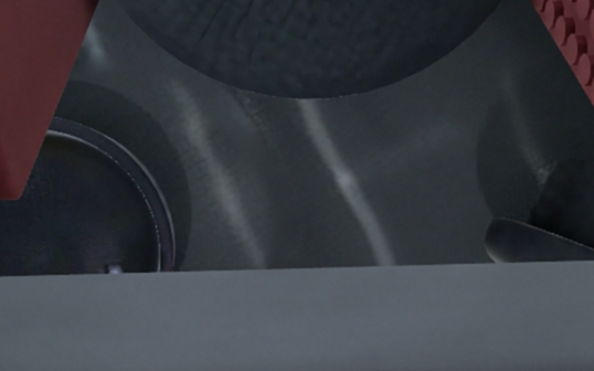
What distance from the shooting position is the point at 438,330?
0.082ft

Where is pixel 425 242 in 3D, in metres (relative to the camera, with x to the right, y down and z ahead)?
(0.031, 0.014, 0.178)

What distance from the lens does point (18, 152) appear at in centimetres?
6.3

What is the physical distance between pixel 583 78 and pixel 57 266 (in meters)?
0.135

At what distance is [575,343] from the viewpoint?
25 millimetres

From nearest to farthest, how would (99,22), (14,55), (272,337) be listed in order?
(272,337), (14,55), (99,22)

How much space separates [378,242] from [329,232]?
0.039ft

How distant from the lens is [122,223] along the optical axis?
0.173m

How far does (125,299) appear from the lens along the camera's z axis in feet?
0.084

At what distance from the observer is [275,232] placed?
176 mm

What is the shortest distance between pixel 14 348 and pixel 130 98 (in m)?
0.154

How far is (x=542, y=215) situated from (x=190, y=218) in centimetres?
7.9

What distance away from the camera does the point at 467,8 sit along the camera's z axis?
0.271 feet

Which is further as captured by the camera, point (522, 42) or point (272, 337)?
point (522, 42)

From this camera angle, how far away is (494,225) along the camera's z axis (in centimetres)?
14.4

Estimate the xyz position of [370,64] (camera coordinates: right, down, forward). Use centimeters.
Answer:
(0.8, -1.4, 8.3)

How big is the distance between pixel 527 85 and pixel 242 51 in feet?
0.360

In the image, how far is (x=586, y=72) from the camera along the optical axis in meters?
0.072

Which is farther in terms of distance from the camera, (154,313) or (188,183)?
(188,183)

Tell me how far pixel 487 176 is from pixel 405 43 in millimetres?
100

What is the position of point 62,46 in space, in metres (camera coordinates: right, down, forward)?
(-0.024, -0.014, 0.076)

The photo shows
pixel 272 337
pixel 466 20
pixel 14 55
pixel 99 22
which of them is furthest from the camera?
pixel 99 22

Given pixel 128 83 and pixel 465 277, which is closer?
pixel 465 277
